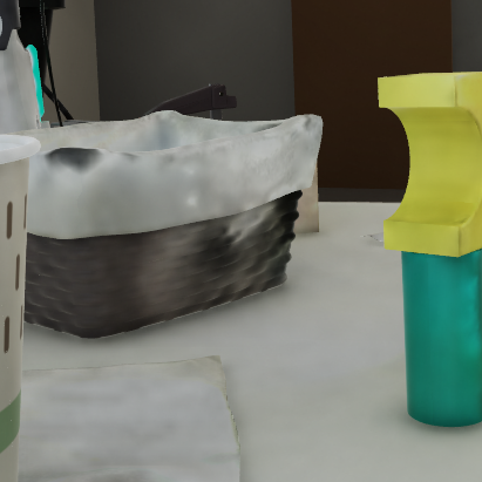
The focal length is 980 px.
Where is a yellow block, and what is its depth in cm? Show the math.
Location: (441, 168)
Opposite edges: (435, 72), (441, 255)
Apparent span = √((441 - 435)² + (255 - 72)²) = 183 px
Actual span ≈ 6.1 cm
Depth = focal length · actual span / apparent span = 980 · 6.1 / 183 = 32.7 cm
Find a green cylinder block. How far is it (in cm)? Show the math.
Location: (434, 395)
Opposite edges: (442, 255), (448, 426)
Apparent span = √((448 - 442)² + (426 - 255)²) = 171 px
Actual span ≈ 5.9 cm
Depth = focal length · actual span / apparent span = 980 · 5.9 / 171 = 33.8 cm
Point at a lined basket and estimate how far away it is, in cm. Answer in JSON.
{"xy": [204, 203], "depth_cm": 48.7}
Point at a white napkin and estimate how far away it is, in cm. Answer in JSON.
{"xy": [201, 447], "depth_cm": 32.8}
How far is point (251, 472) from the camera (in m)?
0.311
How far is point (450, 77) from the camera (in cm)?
32.1
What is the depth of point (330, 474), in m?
0.306
